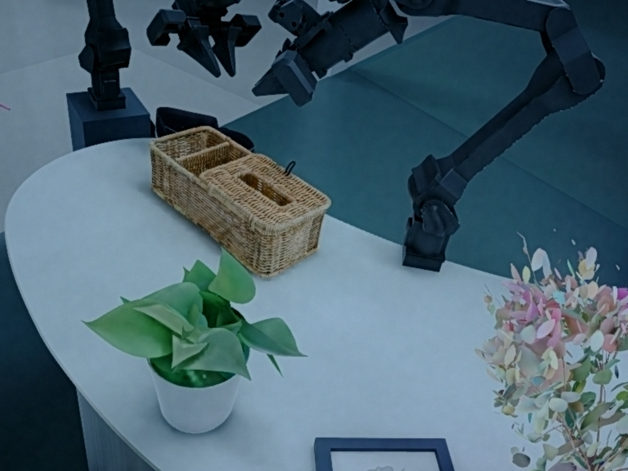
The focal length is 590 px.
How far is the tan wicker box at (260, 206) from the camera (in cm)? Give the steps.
Actual size ≈ 33.0 cm
Endpoints: (172, 134), (316, 251)
Size in pixels = √((316 − 172)² + (251 − 134)²) = 186 px
Depth = focal length × actual size ÷ size in pixels = 590 × 33.0 ÷ 186 = 104.7 cm
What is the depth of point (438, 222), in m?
0.888
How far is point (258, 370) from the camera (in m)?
0.757
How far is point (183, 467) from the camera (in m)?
0.639
